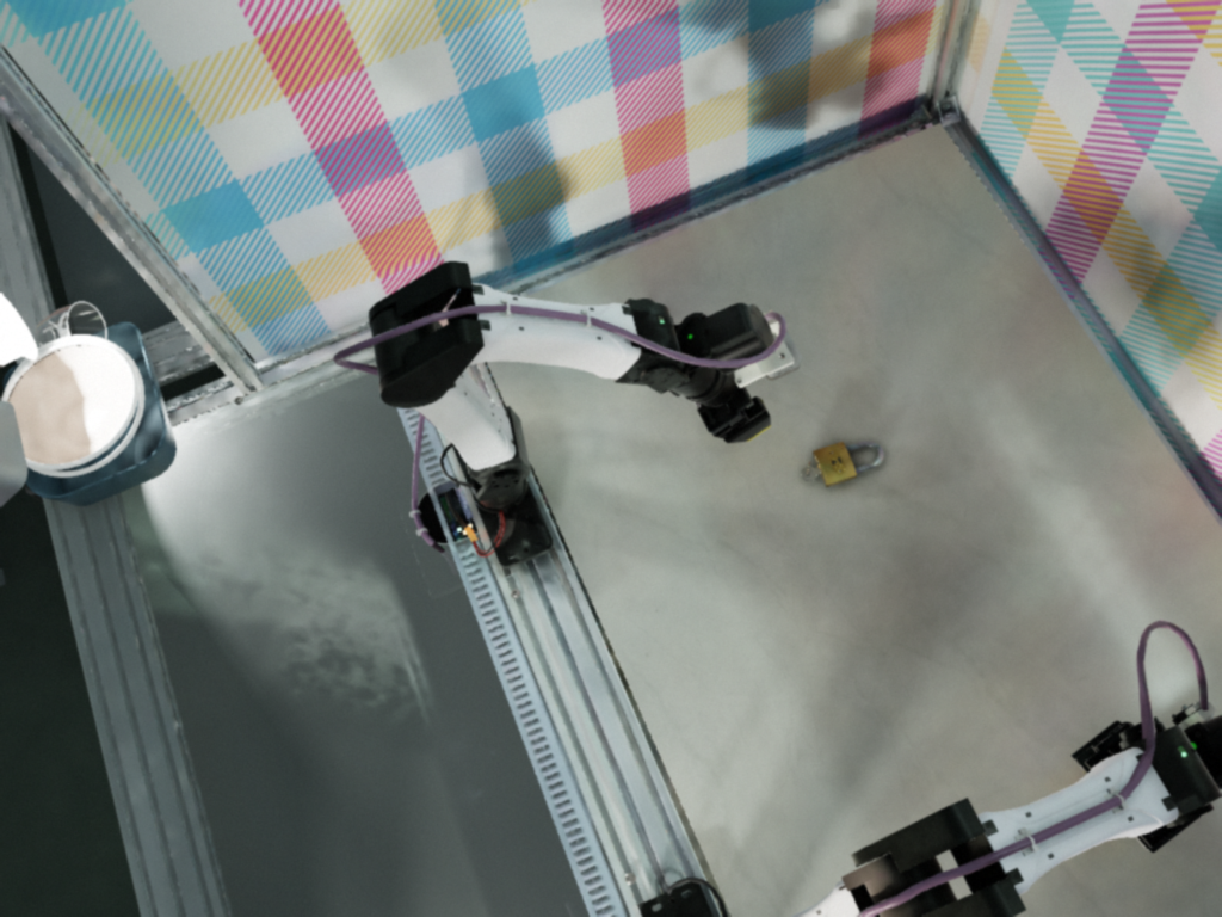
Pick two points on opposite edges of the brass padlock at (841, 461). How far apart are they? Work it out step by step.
True size ≈ 8.2 cm
Opposite edges: (820, 469), (881, 448)
Apparent size = √((881 - 820)² + (469 - 448)²) = 65 px
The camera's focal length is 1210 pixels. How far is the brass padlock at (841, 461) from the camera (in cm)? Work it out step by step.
Distance from the camera = focal length × true size / apparent size = 1210 × 8.2 / 65 = 152.6 cm
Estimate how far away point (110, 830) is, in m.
2.167
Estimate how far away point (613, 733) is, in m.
1.386
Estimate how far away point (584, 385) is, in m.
1.565
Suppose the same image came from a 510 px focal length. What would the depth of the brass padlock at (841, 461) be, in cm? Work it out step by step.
Distance from the camera = focal length × true size / apparent size = 510 × 8.2 / 65 = 64.3 cm
